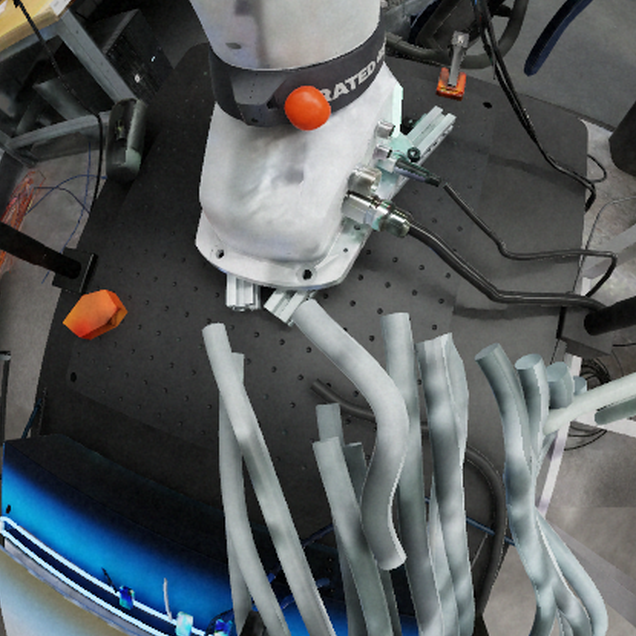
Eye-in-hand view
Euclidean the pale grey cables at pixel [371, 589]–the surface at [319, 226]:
8.9 inches
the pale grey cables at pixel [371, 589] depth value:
2.9 inches
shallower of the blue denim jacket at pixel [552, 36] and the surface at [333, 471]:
The surface at [333, 471]
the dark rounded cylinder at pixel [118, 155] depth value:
14.7 inches
